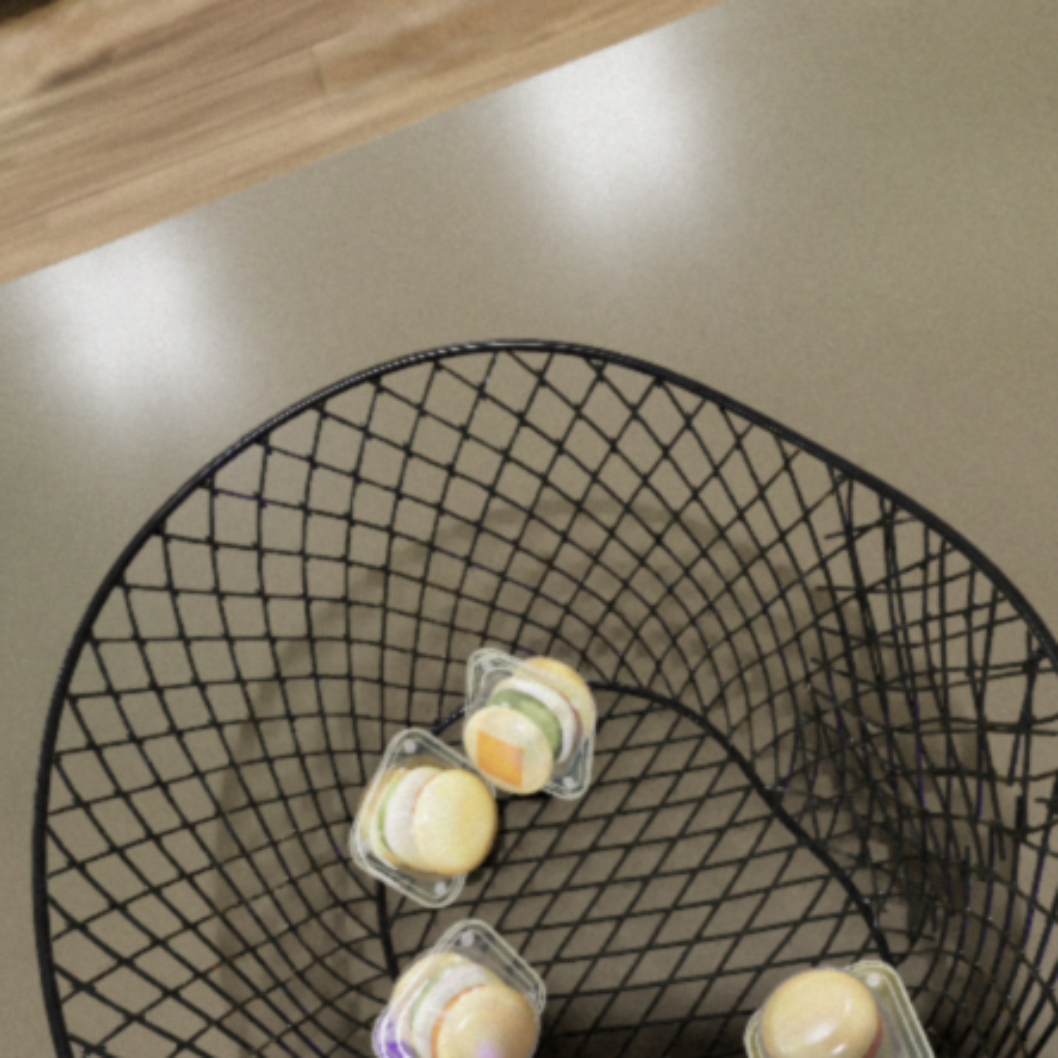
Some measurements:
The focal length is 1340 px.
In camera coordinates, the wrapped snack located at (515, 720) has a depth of 32 centimetres.
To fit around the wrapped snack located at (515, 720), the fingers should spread 3 centimetres.
